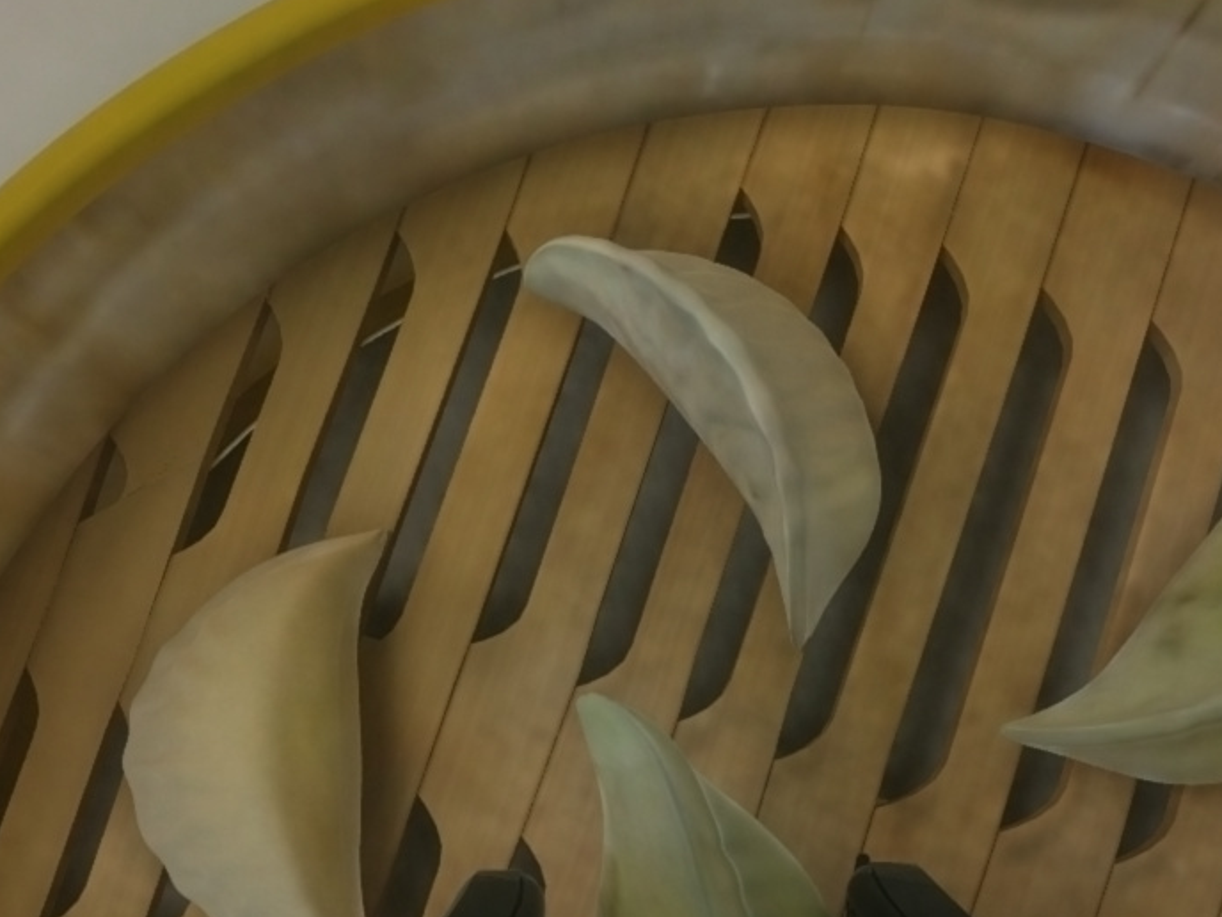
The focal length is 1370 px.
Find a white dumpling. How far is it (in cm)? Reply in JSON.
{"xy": [707, 334], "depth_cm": 15.0}
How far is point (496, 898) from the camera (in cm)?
11.1
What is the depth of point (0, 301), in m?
0.143
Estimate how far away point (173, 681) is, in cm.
16.5
